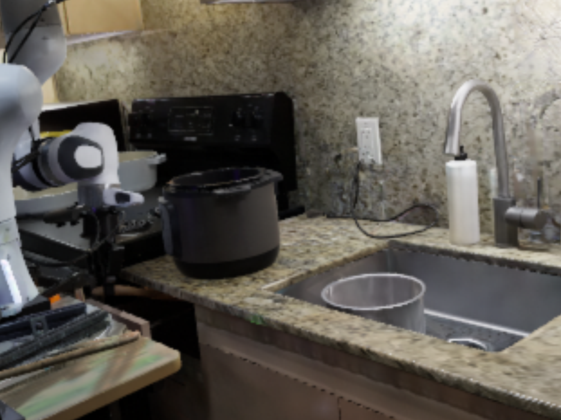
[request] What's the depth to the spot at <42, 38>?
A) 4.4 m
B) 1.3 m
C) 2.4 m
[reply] B
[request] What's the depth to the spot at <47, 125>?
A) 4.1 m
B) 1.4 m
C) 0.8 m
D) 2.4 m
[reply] D
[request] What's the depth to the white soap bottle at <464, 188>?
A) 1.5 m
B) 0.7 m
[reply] A
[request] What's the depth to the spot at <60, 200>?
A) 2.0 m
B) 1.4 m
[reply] A
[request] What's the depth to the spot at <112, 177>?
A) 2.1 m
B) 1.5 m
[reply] B
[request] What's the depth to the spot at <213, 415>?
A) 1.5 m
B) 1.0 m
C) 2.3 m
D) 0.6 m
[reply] A
